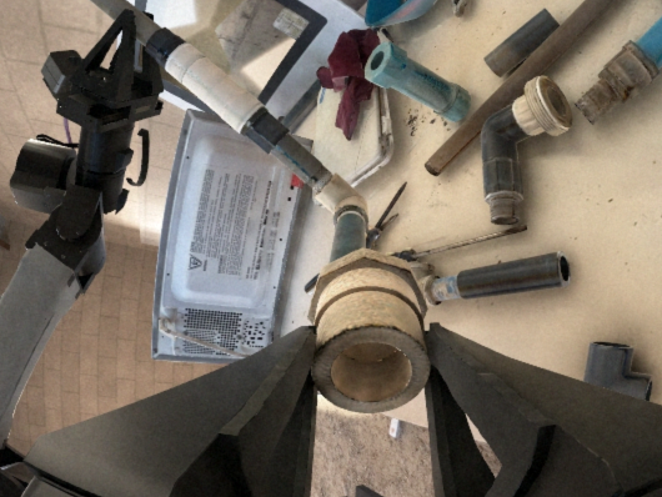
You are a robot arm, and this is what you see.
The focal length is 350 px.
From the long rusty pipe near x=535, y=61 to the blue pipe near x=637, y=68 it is 4 inches.
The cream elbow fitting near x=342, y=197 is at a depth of 11 inches.
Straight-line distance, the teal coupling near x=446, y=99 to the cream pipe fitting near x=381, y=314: 12 inches.
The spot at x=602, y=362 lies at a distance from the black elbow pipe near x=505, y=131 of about 8 inches.
